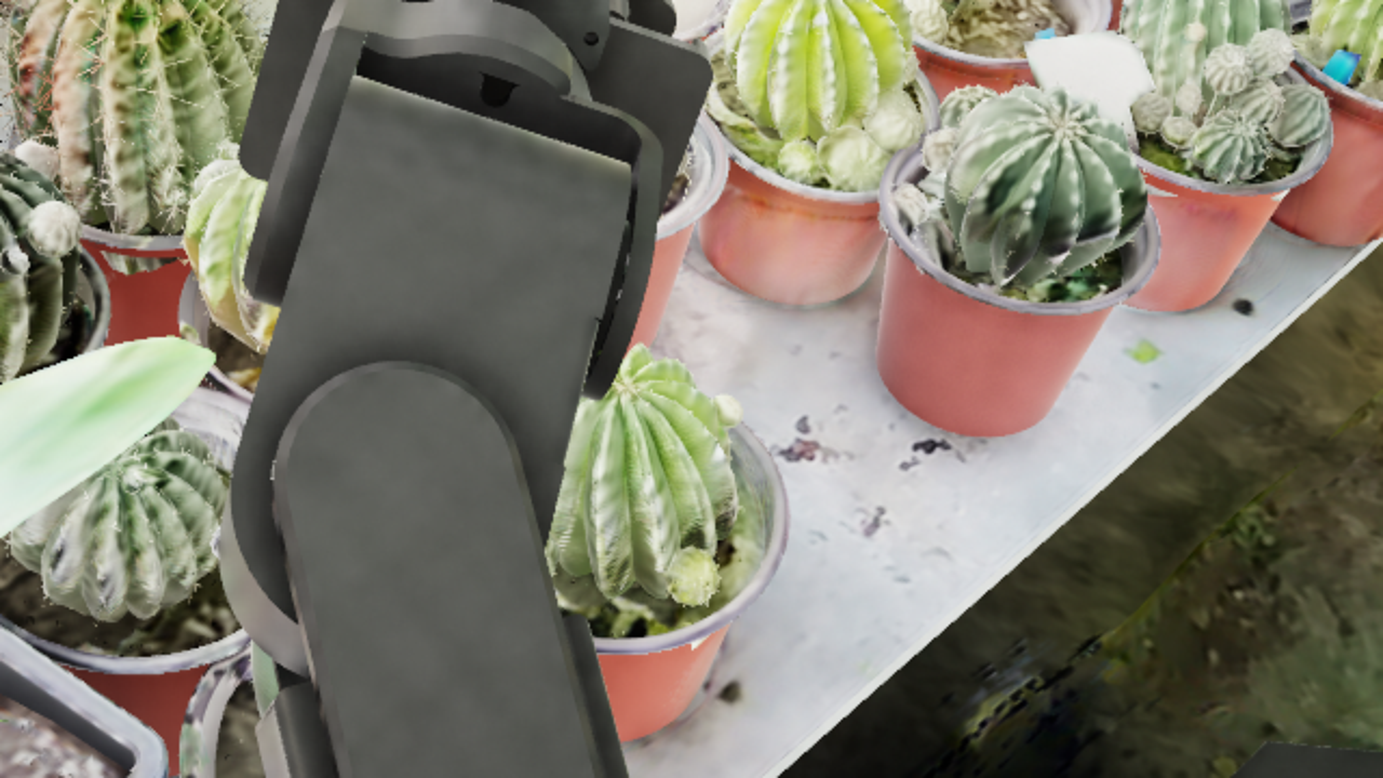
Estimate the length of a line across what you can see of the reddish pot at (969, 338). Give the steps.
Physical size ≈ 10.9 cm
Edge pixels: (886, 256), (1158, 260)
Size in the image = sqrt((1158 - 886)^2 + (260 - 256)^2) = 272 px
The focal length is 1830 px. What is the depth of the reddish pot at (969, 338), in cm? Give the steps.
Depth = focal length * physical size / size in the image = 1830 * 10.9 / 272 = 73.3 cm
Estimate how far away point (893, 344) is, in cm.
77.9
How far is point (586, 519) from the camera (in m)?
0.591
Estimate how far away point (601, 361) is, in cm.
36.1
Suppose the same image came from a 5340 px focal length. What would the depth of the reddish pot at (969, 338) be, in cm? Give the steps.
Depth = focal length * physical size / size in the image = 5340 * 10.9 / 272 = 214.0 cm
